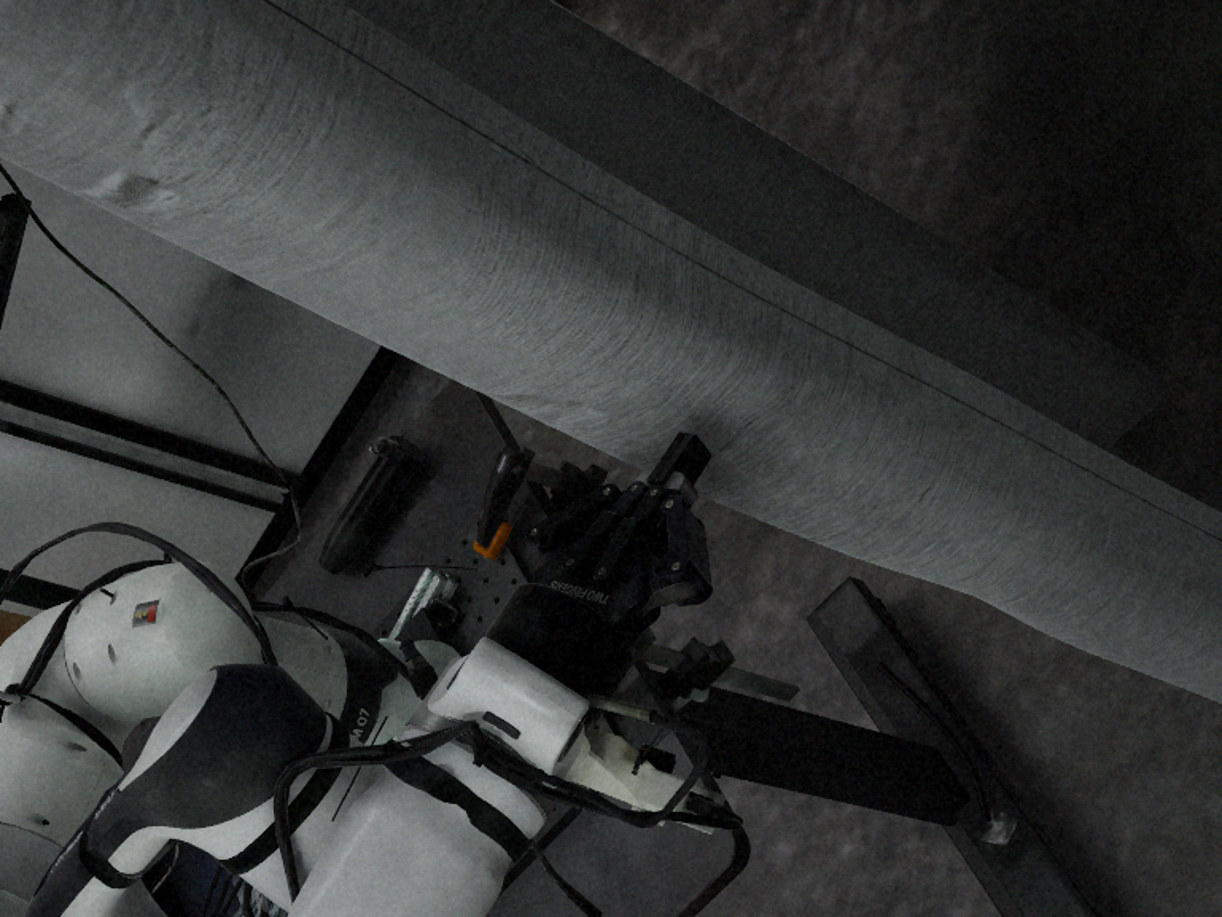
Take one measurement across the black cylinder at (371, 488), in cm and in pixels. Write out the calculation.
Physical size ≈ 15.3 cm
Opposite edges: (320, 566), (405, 439)
Size in pixels = √((405 − 320)² + (566 − 439)²) = 153 px
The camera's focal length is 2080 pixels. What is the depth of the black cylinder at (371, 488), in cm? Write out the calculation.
Distance = focal length × physical size / size in pixels = 2080 × 15.3 / 153 = 208.0 cm
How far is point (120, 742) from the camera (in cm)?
165.0
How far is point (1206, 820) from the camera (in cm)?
233.4
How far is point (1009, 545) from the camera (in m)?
1.42
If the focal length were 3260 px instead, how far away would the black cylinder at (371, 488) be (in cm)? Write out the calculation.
Distance = focal length × physical size / size in pixels = 3260 × 15.3 / 153 = 326.0 cm
